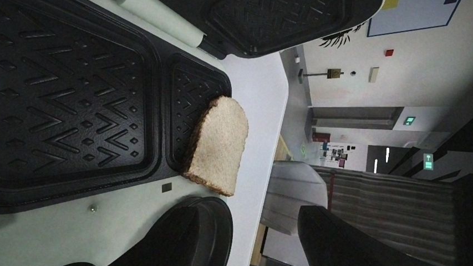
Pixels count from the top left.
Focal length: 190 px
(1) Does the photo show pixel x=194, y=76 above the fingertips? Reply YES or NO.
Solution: YES
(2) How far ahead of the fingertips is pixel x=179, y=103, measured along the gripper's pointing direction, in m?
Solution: 0.12 metres
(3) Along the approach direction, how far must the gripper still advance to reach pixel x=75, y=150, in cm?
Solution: 3 centimetres
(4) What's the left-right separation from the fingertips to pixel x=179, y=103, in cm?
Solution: 7 centimetres left
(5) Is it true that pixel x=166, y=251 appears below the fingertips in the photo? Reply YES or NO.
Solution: YES
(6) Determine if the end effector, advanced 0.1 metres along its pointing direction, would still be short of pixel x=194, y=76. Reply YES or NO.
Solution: YES
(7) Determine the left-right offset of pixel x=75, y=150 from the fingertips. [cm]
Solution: 12 centimetres left
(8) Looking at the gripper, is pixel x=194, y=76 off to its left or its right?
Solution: left
